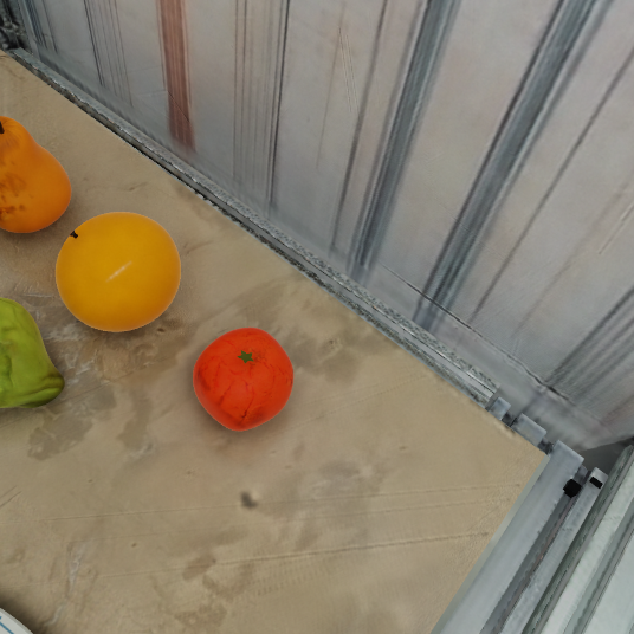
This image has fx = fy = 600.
The yellow-green fruit near column 0, row 343 appears at a camera distance of 33.3 cm.
The point at column 116, row 480 appears at a camera distance of 35.0 cm.
The orange pear near column 25, row 175 appears at a camera distance of 40.0 cm.
The yellow-orange round fruit near column 96, row 284 appears at a camera distance of 35.1 cm.
The point at column 183, row 1 appears at a camera distance of 46.9 cm.
The orange-red round fruit near column 259, row 370 appears at a camera distance of 34.6 cm.
The point at column 439, row 616 appears at a camera distance of 33.0 cm.
